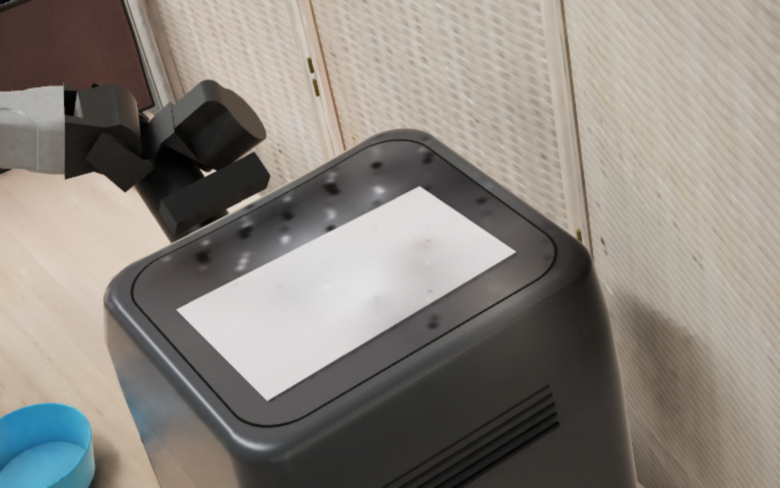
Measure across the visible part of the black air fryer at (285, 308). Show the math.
Physical span ≈ 35.2 cm
Edge pixels: (103, 308), (608, 308)
Apparent span = 608 - 103 = 505 px
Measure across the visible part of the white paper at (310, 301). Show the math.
Physical span ≈ 19.9 cm
Edge pixels: (221, 355), (459, 213)
Apparent span = √((459 - 221)² + (355 - 213)²) = 277 px
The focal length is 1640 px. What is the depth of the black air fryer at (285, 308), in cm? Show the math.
Distance = focal length · physical span / apparent span = 1640 · 35.2 / 505 = 114.3 cm
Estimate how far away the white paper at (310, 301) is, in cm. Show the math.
Distance = focal length · physical span / apparent span = 1640 · 19.9 / 277 = 117.8 cm
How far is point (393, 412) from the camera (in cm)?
104.7
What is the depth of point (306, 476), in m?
1.029
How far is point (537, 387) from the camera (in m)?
1.107
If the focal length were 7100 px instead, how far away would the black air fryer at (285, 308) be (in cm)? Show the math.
Distance = focal length · physical span / apparent span = 7100 · 35.2 / 505 = 494.9 cm
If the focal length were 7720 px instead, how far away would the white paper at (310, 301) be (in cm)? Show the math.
Distance = focal length · physical span / apparent span = 7720 · 19.9 / 277 = 554.6 cm
